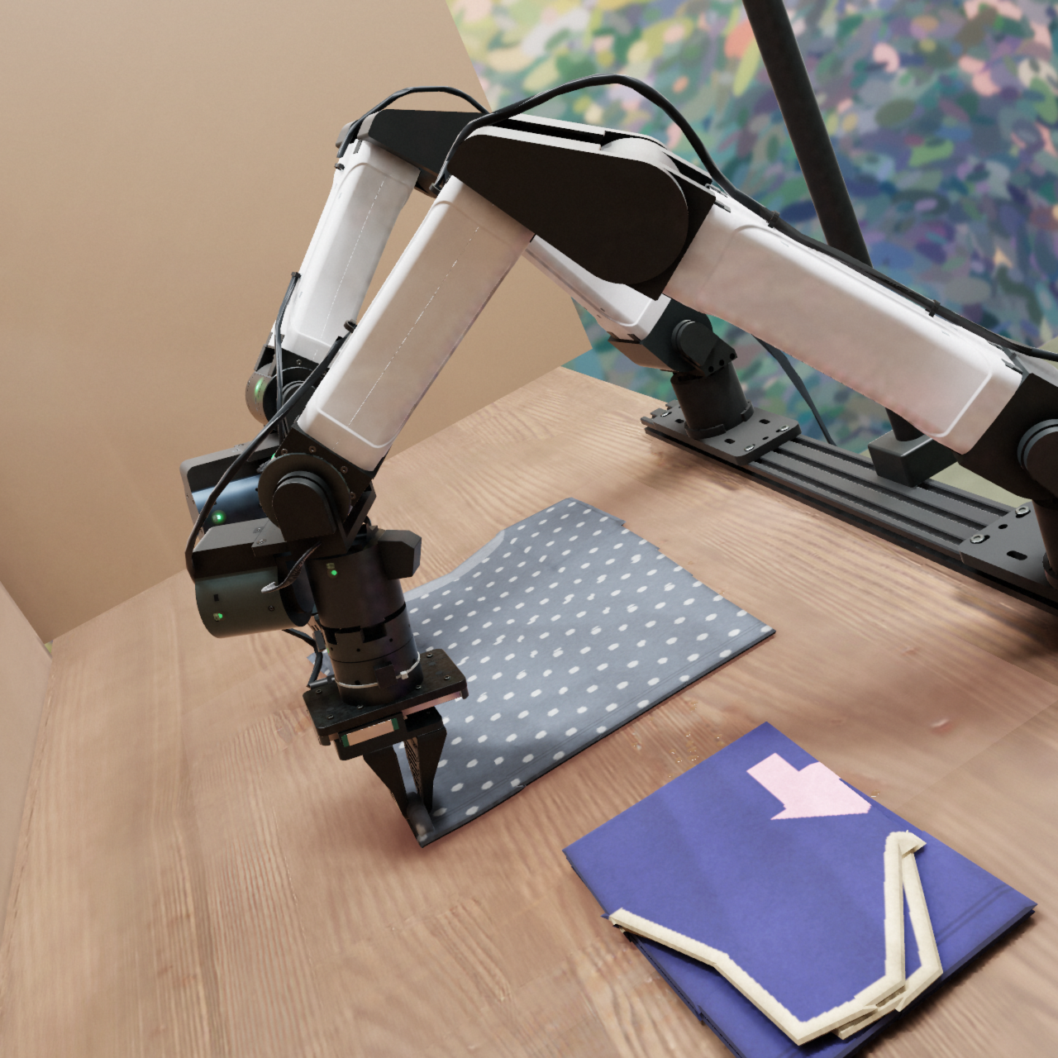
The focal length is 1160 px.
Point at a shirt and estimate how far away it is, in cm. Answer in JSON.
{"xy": [703, 865], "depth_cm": 63.1}
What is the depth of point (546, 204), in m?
0.590
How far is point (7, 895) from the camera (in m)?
0.965
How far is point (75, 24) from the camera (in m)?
1.364
